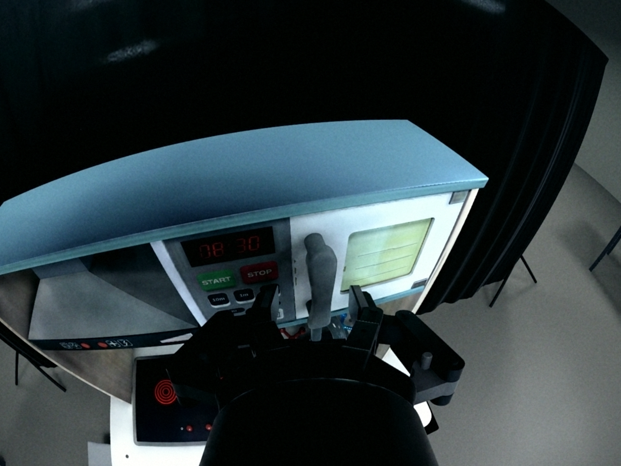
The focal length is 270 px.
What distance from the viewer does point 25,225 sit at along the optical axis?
0.466ft

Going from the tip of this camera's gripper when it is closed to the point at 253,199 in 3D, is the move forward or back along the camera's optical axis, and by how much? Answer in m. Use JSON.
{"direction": "back", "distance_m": 0.039}

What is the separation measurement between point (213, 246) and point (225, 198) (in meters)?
0.031

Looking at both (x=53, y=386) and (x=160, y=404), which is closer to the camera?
(x=160, y=404)

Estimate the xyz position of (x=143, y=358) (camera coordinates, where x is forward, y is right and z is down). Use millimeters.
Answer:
(436, -343, 257)

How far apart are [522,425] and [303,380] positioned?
1645 mm

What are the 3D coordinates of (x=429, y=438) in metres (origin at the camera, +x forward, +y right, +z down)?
(0.891, 0.541, 0.934)

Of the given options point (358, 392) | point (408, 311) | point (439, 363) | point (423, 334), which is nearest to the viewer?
point (358, 392)

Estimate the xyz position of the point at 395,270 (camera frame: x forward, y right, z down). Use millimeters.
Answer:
(244, 81, 35)

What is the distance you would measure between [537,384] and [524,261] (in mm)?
811

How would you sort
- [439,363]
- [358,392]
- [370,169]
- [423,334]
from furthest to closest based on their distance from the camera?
[370,169] > [423,334] > [439,363] > [358,392]

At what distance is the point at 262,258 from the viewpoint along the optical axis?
0.181m

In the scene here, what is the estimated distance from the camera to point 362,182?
0.554 feet

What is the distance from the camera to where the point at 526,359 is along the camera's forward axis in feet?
3.600

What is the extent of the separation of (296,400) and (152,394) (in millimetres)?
513

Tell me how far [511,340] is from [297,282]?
167.7cm

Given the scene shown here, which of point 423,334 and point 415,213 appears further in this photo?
point 415,213

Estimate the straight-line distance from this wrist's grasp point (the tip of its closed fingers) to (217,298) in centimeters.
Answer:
7.6

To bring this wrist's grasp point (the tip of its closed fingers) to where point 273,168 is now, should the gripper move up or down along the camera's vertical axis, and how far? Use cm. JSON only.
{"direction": "up", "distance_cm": 9.3}

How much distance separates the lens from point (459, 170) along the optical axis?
0.615 ft

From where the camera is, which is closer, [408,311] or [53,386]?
[408,311]

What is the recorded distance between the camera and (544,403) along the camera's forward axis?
87.4 centimetres

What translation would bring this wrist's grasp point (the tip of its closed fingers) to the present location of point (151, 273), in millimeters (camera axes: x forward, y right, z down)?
(31, -155, -10)

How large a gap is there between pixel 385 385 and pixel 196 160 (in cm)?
19.8

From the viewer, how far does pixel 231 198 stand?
15.7 centimetres

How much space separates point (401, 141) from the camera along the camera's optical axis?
0.726 feet

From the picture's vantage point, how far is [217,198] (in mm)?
157
